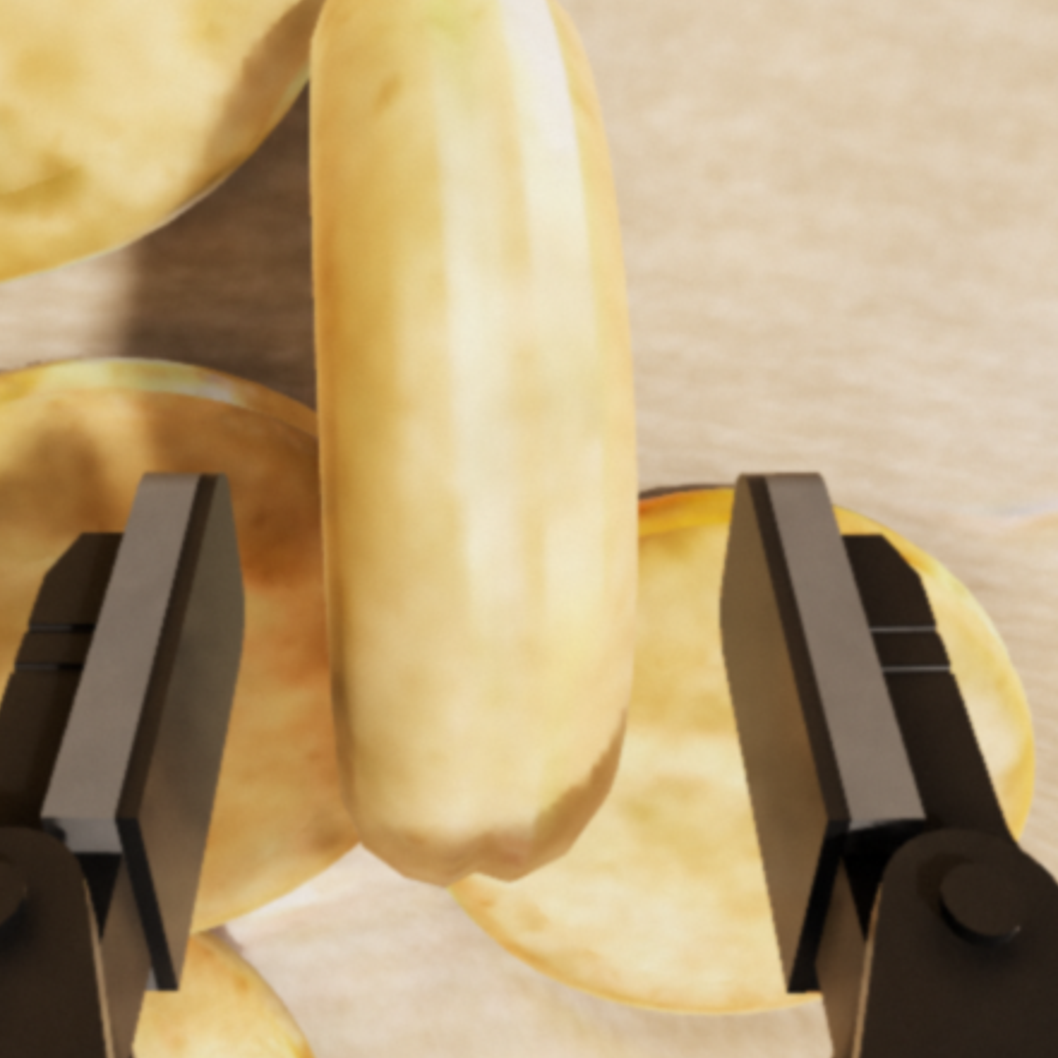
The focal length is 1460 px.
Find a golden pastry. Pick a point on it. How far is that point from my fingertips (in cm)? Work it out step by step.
Where the fingertips would meet: pixel (482, 579), depth ≈ 13.1 cm
Golden pastry: pixel (421, 536), depth ≈ 11.0 cm
Ahead = object depth - fingertip depth = 11.0 - 13.1 = -2.1 cm
Right of the fingertips ≈ -0.5 cm
Down from the fingertips ≈ -0.7 cm
Distance = √(ahead² + right² + down²) = √((-2.1)² + (-0.5)² + (-0.7)²) = 2.3 cm
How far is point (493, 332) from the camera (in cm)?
11.1
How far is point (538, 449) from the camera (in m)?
0.11
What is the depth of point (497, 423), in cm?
11.1
